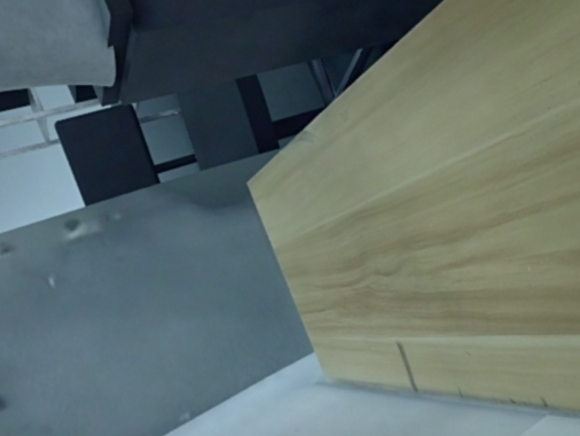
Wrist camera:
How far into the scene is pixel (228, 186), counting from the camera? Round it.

The depth is 109 centimeters.

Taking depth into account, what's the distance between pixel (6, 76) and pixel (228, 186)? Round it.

roughly 65 centimeters

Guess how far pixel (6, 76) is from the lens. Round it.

About 45 centimeters.

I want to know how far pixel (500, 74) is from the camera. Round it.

It's roughly 35 centimeters from the lens.

